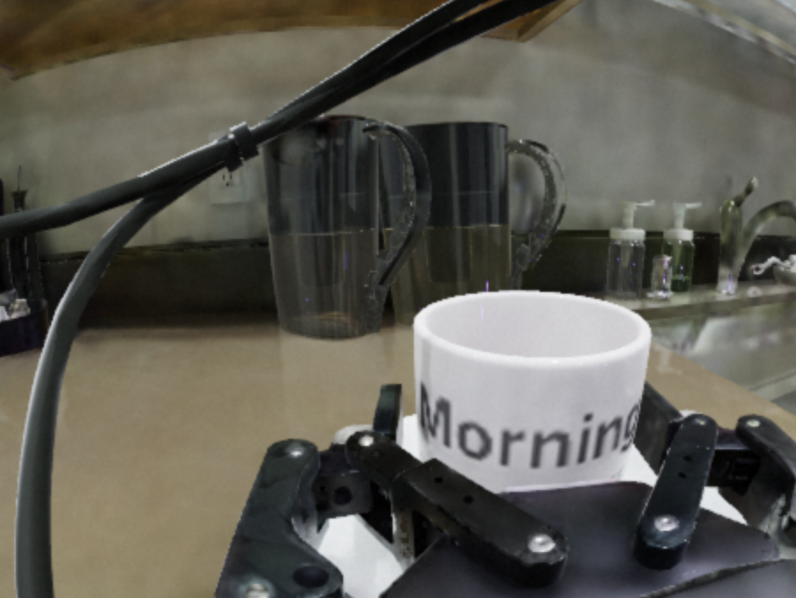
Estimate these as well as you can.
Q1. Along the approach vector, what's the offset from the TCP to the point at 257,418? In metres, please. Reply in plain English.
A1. In the pointing direction, the distance still to close between the jaws and the point at 257,418 is 0.122 m.

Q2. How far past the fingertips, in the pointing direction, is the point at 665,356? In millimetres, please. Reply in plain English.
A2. In the gripper's forward direction, the gap from the tips to the point at 665,356 measures 236 mm.

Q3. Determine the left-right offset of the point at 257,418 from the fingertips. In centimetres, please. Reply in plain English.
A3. The lateral offset of the point at 257,418 from the gripper fingertips is 16.9 cm to the left.

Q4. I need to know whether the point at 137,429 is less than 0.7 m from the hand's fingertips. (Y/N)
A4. Y

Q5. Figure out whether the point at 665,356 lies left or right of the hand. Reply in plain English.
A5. To reach the point at 665,356, the hand has to go right.

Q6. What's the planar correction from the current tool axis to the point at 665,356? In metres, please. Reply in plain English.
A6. In the gripper's own frame, pointing the fingers straight at the point at 665,356 calls for a shift of 0.222 m to the right and 0.087 m down.

